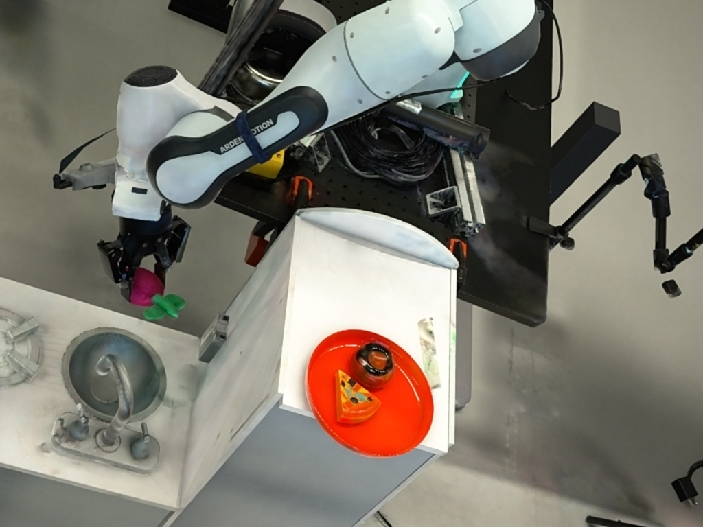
<question>What's the distance from my viewpoint to the orange toy pizza slice @ 349,392? Report lengths in meters. Answer in a sentence.</question>
<answer>I'd say 1.75 m.</answer>
<question>What's the distance from my viewpoint to the black cylinder @ 414,116? Report lengths in meters. Answer in a sentence.</question>
<answer>I'd say 2.16 m.</answer>
<question>What's the distance from my viewpoint to the purple toy @ 149,283? Report lengths in meters. Answer in a sentence.</question>
<answer>I'd say 1.97 m.</answer>
<question>What's the distance from my viewpoint to the white cabinet @ 397,230? Report lengths in meters. Answer in a sentence.</question>
<answer>I'd say 1.91 m.</answer>
<question>What's the distance from my viewpoint to the surface at 160,410? Report lengths in meters. Answer in a sentence.</question>
<answer>I'd say 2.08 m.</answer>
<question>What's the distance from my viewpoint to the surface at 550,203? Report lengths in meters. Answer in a sentence.</question>
<answer>I'd say 2.85 m.</answer>
<question>is the surface at 498,143 more distant from the lens than the surface at 404,232</question>
<answer>yes</answer>
